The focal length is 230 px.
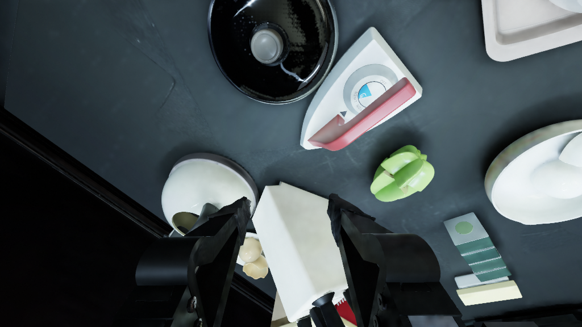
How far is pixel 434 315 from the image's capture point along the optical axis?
72 mm

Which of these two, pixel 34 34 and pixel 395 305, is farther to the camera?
pixel 34 34

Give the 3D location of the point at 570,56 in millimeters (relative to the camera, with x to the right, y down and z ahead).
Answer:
(232, -89, 194)

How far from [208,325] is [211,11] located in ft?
0.767

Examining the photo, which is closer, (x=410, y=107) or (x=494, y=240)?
(x=410, y=107)

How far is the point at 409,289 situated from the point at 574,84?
26.7cm

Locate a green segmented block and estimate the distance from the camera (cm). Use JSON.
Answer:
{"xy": [479, 265], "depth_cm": 30.1}

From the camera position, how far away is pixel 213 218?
12.3cm

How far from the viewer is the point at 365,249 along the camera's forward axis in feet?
0.325

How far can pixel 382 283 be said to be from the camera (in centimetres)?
8.4

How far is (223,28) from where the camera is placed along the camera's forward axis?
0.681 feet

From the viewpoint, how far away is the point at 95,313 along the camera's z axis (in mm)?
310

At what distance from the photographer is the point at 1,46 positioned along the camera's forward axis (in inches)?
10.43

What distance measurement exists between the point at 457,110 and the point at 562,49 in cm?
8.2

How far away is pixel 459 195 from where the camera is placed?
290 millimetres

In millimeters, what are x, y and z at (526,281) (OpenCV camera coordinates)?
(365, 183, 363)

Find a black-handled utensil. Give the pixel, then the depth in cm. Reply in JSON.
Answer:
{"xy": [328, 315], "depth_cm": 20.9}

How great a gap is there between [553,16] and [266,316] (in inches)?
24.35

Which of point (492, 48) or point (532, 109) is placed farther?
point (532, 109)
